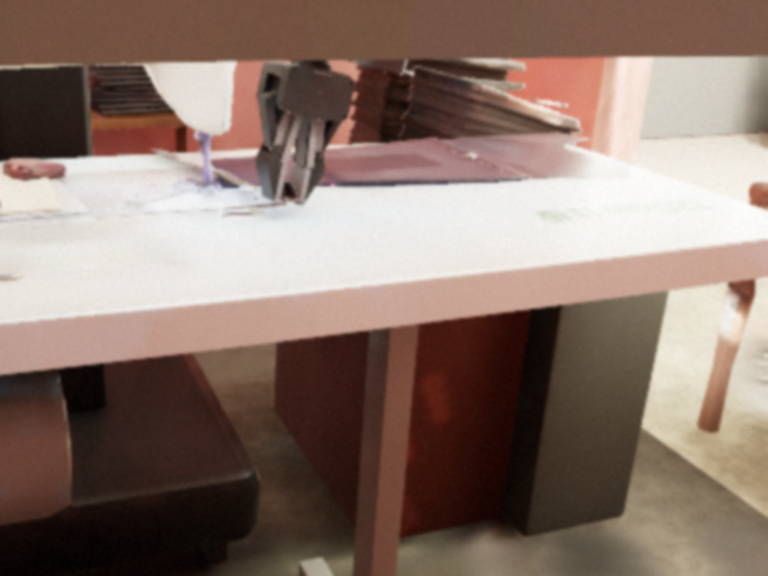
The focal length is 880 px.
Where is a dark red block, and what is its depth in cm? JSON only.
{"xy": [29, 174], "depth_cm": 96.8}
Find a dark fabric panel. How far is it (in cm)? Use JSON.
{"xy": [356, 170], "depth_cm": 105.9}
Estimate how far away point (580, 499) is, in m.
1.63
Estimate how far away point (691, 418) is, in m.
2.05
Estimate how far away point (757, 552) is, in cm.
159.7
